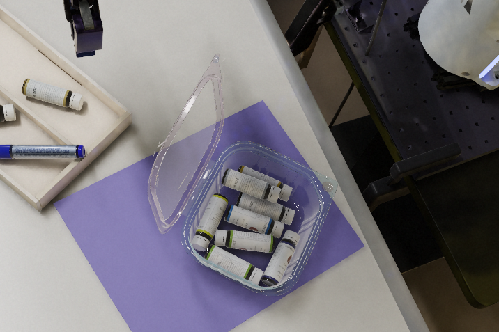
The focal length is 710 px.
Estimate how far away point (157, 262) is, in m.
0.92
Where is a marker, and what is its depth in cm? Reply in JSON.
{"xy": [58, 149], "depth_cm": 90.8}
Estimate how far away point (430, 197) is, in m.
1.00
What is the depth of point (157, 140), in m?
0.98
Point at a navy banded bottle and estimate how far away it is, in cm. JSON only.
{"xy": [273, 266], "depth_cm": 91.8}
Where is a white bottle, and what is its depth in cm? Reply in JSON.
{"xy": [60, 97], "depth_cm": 95.2}
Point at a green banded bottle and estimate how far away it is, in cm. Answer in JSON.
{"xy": [260, 246], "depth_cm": 92.7}
